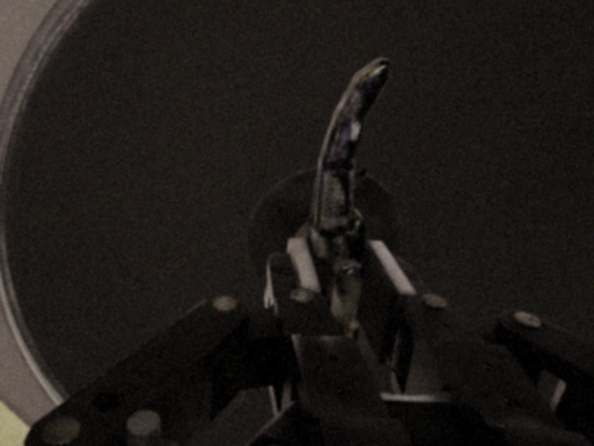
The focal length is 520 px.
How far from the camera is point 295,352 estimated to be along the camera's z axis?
0.097 metres

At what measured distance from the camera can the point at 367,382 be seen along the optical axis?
0.298 feet

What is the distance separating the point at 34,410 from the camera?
1.070 ft

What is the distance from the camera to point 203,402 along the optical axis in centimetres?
10.3
